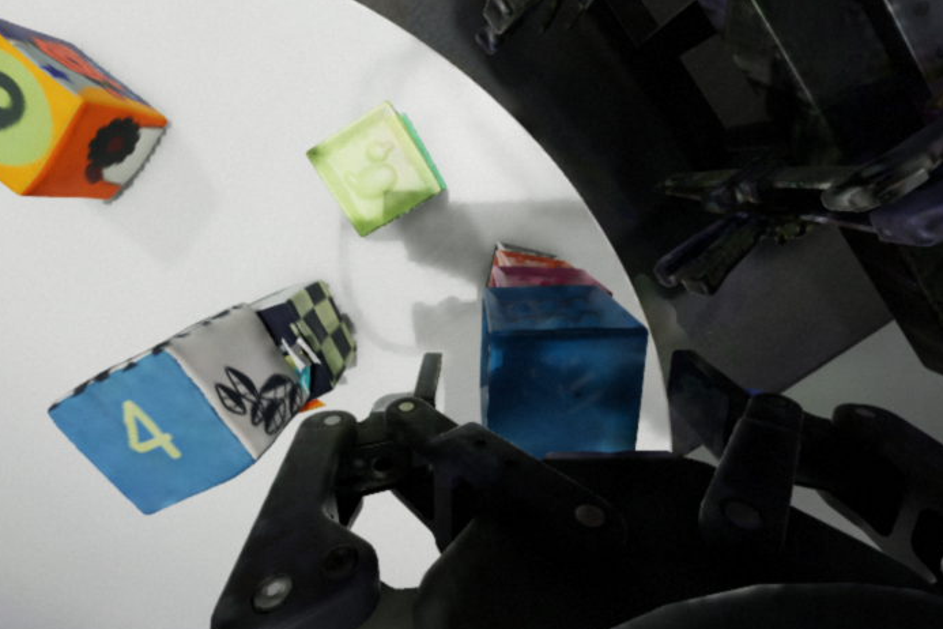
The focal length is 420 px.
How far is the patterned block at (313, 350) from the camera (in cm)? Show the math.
Real size ≈ 8.4 cm
Edges: (285, 287), (332, 390)
Apparent size = √((332 - 285)² + (390 - 287)²) = 113 px
Depth = focal length × real size / apparent size = 420 × 8.4 / 113 = 31.2 cm
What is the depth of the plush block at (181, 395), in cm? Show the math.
Real size ≈ 7.9 cm
Edges: (155, 346), (226, 481)
Apparent size = √((226 - 155)² + (481 - 346)²) = 153 px
Depth = focal length × real size / apparent size = 420 × 7.9 / 153 = 21.7 cm
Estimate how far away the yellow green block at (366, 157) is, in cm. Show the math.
Real size ≈ 5.4 cm
Edges: (347, 125), (402, 214)
Apparent size = √((402 - 347)² + (214 - 125)²) = 105 px
Depth = focal length × real size / apparent size = 420 × 5.4 / 105 = 21.6 cm
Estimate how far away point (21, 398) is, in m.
0.39
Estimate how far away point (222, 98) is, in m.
0.32
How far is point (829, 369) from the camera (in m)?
1.11
